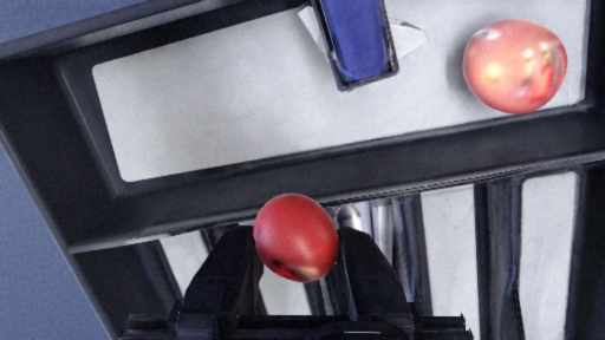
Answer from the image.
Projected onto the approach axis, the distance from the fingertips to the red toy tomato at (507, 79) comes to 0.048m.
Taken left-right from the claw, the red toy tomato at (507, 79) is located 0.092m to the right.
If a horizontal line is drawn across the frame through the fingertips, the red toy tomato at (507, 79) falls above it.
